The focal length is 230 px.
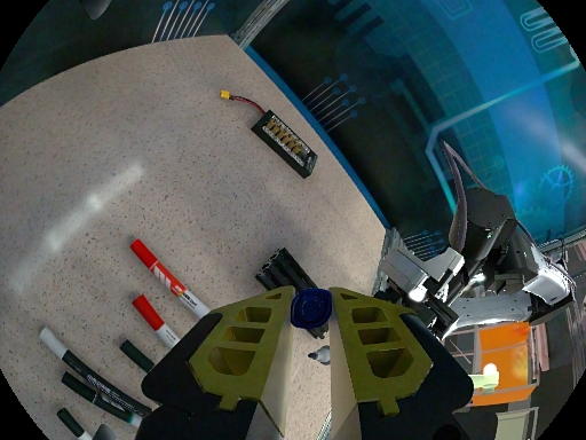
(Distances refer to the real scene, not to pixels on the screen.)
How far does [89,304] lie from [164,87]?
12.73 inches

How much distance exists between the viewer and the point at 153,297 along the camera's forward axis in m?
0.203

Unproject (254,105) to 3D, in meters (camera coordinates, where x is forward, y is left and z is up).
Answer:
(0.396, 0.074, 0.220)

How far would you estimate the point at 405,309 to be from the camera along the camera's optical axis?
6.3 centimetres

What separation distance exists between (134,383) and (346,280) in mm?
392

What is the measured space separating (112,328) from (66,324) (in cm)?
5.4

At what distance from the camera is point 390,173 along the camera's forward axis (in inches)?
22.82

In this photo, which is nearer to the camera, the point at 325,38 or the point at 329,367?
the point at 329,367

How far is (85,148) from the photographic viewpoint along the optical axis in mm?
182

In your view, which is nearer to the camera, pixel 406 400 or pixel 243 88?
pixel 406 400

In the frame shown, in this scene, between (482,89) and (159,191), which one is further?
(482,89)

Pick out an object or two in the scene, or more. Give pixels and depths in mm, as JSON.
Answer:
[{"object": "black charging board", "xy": [286, 141], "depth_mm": 408}, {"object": "black pen", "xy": [145, 409], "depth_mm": 137}]

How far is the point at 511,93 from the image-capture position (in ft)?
0.935

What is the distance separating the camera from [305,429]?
0.831 ft

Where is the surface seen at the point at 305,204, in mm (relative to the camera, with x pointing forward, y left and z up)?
(415, -22, 28)

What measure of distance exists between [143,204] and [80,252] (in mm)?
95

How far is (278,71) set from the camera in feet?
1.712

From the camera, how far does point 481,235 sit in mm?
162
